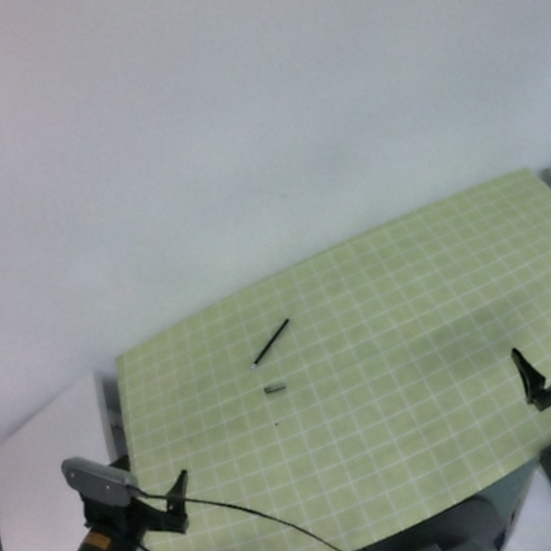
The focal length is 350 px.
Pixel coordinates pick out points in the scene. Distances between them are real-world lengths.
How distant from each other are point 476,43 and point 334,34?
0.974 ft

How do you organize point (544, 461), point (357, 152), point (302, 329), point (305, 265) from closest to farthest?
point (544, 461) < point (357, 152) < point (302, 329) < point (305, 265)

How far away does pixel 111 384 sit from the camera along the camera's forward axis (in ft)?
3.035

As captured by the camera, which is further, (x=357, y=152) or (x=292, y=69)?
(x=357, y=152)

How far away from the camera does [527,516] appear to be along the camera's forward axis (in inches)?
14.45

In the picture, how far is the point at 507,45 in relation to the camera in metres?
0.507

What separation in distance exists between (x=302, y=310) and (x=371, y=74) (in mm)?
483

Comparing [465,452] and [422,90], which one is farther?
[422,90]

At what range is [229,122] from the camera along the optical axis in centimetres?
54.0

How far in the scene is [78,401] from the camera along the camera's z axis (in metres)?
0.810

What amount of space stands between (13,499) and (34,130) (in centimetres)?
99.0

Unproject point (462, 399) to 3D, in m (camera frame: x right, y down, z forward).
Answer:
(0.317, 0.207, 0.512)

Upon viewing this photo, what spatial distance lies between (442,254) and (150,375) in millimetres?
716

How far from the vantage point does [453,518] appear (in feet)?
2.532

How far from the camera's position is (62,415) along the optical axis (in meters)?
0.803

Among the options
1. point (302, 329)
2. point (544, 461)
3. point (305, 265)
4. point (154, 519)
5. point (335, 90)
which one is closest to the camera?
point (154, 519)

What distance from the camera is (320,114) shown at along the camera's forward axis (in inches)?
22.49

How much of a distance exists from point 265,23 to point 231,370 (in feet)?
2.070

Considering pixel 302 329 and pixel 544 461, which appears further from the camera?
pixel 302 329

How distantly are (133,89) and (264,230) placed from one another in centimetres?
38.3

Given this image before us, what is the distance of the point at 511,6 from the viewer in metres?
0.441

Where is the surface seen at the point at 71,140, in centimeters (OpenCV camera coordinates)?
(-32.4, -21.8, 47.0)

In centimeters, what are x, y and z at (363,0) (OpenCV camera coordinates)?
(11.6, -44.0, 43.0)
